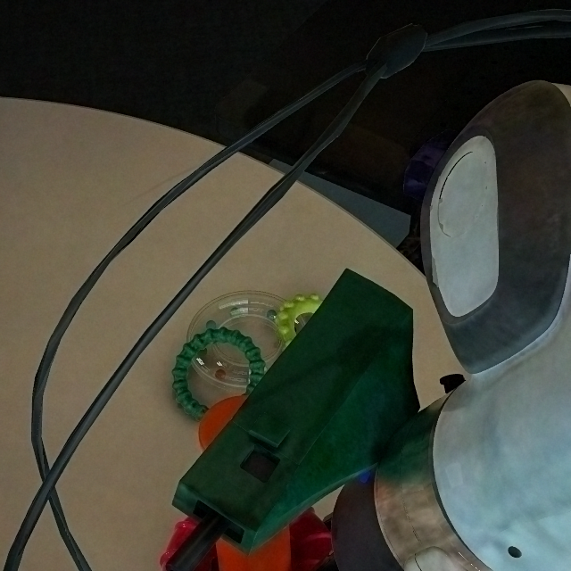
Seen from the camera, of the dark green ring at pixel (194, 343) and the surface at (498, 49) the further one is the surface at (498, 49).
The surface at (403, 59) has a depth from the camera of 44 centimeters.
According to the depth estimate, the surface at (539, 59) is 118 centimeters from the camera.
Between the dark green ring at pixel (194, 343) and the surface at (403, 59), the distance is 44 centimeters.
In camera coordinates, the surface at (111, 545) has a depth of 79 centimeters.
